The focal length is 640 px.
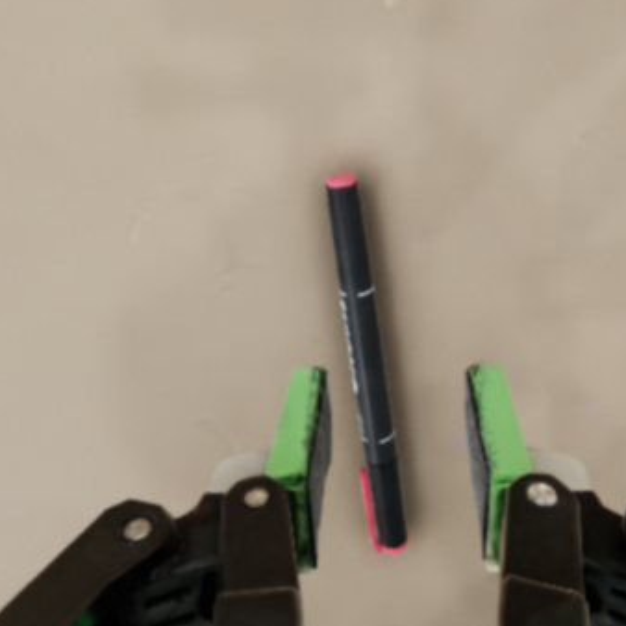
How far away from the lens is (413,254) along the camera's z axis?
7.42 inches

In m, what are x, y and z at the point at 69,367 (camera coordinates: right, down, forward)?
(-0.077, 0.014, 0.222)

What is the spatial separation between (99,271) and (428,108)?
0.367 feet

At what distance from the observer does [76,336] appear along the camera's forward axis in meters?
0.216

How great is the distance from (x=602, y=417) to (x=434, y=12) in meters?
0.139

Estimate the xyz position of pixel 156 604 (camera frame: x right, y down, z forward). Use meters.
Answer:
(-0.024, 0.044, 0.115)

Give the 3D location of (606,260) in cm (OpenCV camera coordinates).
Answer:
(8.8, -1.7, 18.2)

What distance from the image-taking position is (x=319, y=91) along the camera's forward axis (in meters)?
0.168

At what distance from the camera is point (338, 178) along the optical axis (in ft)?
0.564

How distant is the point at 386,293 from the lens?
0.196 meters

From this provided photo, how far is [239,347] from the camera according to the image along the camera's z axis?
0.211m

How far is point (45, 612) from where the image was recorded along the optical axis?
10.6 cm

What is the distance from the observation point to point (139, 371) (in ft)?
0.720

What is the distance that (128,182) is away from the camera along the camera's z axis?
188 millimetres
